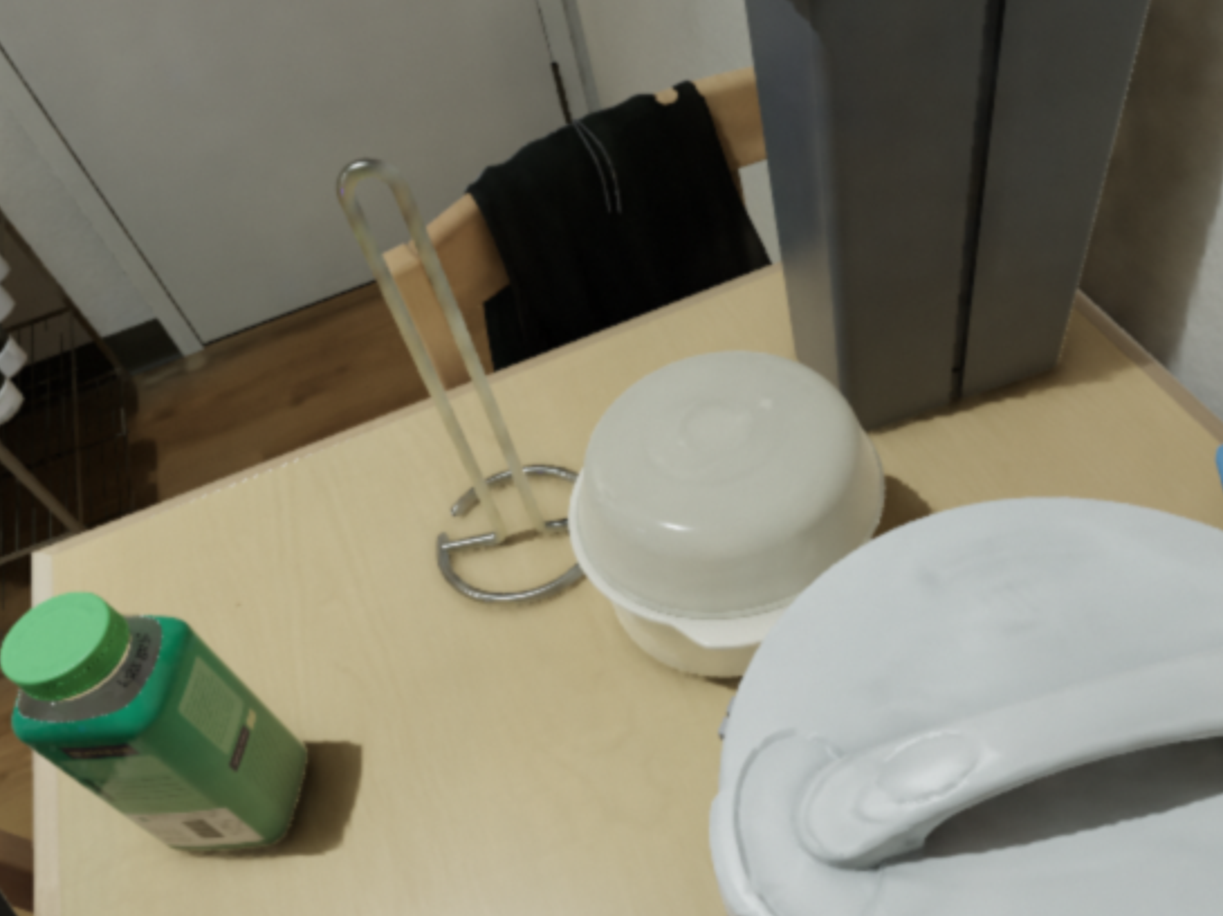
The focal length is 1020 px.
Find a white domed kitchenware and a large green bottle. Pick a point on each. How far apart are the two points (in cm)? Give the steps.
White domed kitchenware: at (730, 490), depth ≈ 59.5 cm
Large green bottle: at (131, 728), depth ≈ 53.8 cm
Gap in the image plane ≈ 34.2 cm
Depth gap = 59.5 - 53.8 = 5.7 cm
Total distance = √(gap in the image plane² + depth gap²) = √(34.2² + 5.7²) = 34.7 cm
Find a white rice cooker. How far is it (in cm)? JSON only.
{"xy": [1046, 876], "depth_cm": 35.2}
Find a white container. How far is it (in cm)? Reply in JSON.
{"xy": [676, 638], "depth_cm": 65.4}
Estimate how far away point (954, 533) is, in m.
0.435
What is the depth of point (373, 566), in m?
0.793
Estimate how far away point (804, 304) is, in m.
0.768
